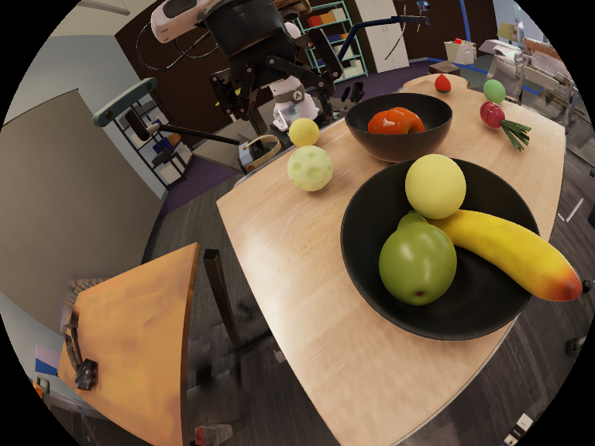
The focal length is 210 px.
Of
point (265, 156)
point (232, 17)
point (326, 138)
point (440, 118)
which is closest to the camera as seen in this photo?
point (232, 17)

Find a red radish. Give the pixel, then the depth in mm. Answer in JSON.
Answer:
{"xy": [489, 116], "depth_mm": 234}

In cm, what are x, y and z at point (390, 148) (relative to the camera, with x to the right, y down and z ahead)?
(11.9, -9.6, 24.6)

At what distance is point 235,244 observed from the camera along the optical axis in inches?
11.85

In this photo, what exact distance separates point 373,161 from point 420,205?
169 mm

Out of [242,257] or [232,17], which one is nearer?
[232,17]

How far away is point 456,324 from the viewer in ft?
0.40

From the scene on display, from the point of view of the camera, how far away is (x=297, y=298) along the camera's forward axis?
21.2 cm

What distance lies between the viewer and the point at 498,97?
271 mm

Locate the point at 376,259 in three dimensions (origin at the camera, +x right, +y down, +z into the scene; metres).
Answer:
(0.076, 0.035, 0.194)

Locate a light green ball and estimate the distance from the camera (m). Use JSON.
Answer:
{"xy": [312, 161], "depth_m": 0.264}

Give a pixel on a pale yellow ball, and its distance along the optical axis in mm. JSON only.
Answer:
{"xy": [438, 183], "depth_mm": 141}

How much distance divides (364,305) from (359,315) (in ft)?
0.04

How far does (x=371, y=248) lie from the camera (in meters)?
0.20

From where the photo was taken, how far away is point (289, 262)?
24.6 cm

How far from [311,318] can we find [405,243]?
0.11 meters

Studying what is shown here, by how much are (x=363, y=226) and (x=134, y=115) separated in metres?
0.49

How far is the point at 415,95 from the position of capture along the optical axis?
291mm

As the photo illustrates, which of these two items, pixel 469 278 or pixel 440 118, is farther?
pixel 440 118

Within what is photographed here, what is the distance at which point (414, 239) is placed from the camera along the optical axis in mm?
132
